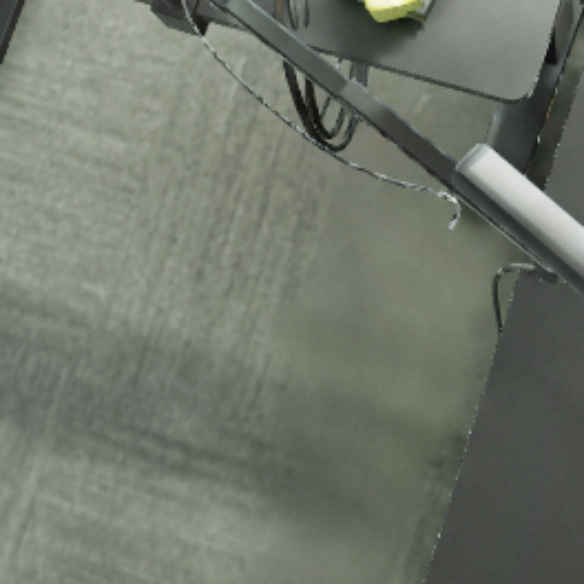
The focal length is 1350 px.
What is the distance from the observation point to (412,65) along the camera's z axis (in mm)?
1491

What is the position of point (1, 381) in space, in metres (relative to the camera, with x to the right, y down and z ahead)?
(-0.509, 0.157, 2.374)

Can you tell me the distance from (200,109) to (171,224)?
207mm

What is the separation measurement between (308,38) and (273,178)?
79.4 cm

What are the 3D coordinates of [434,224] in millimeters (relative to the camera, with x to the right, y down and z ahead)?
(236, -112, 2234)

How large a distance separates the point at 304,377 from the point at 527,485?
84.0 centimetres

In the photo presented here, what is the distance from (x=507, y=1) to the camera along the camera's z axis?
58.15 inches

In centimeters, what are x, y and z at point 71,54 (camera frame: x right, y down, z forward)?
(-39.2, -42.4, 242.4)

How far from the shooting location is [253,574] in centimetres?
222.8

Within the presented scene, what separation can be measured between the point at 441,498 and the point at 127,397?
22.22 inches

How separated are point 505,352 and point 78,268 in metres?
1.088

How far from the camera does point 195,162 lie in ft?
7.691

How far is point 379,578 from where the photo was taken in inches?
85.80

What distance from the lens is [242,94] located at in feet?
7.681

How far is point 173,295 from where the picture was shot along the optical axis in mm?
2322

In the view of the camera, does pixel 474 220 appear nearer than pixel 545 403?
No

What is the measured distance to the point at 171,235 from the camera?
2337 millimetres

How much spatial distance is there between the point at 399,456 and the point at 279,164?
0.535 metres

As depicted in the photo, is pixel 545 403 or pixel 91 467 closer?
pixel 545 403

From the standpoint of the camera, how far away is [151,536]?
227.6 cm
